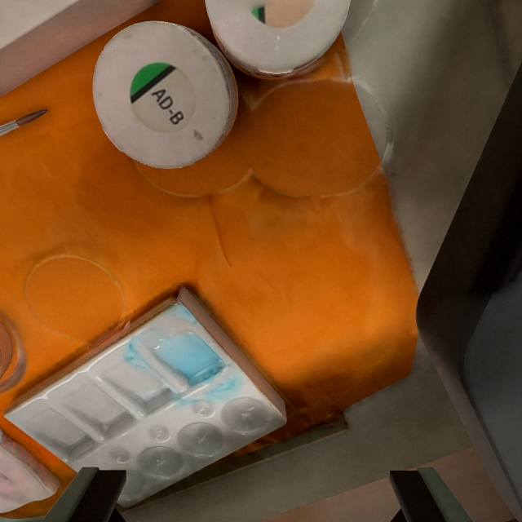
Prompt: How far left or right should I steer the arm to line up with the white palette at <193, 413>?
Response: 4.8 cm left

Prompt: The fine brush at <19, 122>: left or right of the hand?
Response: left

Prompt: Tell me the horizontal and vertical moves to align the end effector with the surface at <301, 103>.
Response: 2.3 cm right, 12.8 cm up

Prompt: Need the left-right offset of the surface at <40, 308> wrt the fingertips.
Response: 15.0 cm left

Prompt: If we only count the gripper's forward direction, how far is the surface at <40, 308> from the fingertips?
Response: 15.2 cm

Prompt: Is the surface at <137, 437> right of the gripper or left of it?
Response: left

Prompt: How far must I push the gripper forward so the fingertips line up with the white palette at <193, 413>?
Response: 15.3 cm

